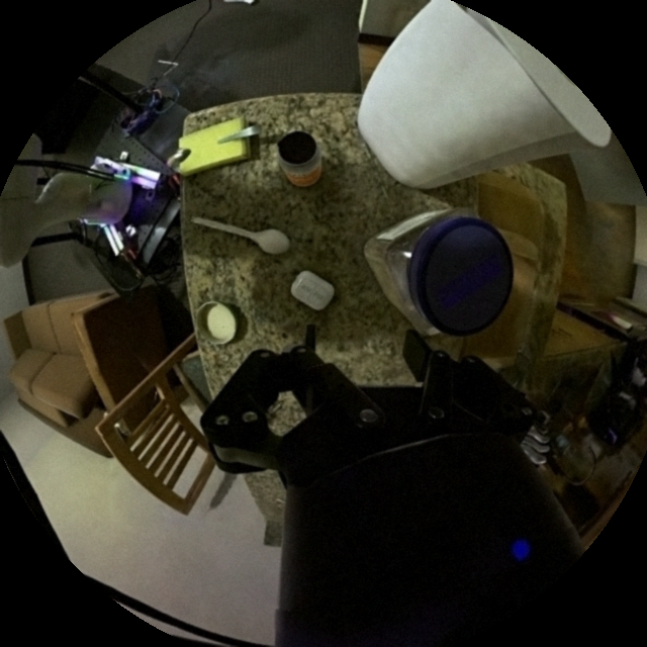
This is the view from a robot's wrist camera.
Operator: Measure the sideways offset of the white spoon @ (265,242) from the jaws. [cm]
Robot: Left: 11.0 cm.
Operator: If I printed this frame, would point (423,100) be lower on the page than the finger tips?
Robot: No.
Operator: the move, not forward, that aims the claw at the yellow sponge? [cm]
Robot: Left: 19.2 cm, up: 20.5 cm.
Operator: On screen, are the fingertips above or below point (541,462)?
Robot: Above.
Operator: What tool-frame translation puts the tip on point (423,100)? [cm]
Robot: Right: 5.4 cm, up: 19.7 cm, forward: 2.2 cm.
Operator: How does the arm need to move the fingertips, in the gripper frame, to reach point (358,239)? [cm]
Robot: Right: 2.6 cm, up: 6.5 cm, forward: 20.2 cm.
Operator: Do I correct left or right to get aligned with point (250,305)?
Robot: Left.
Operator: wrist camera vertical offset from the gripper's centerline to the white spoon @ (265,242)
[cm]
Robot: Up: 6.3 cm.
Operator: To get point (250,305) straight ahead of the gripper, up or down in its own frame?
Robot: Down.
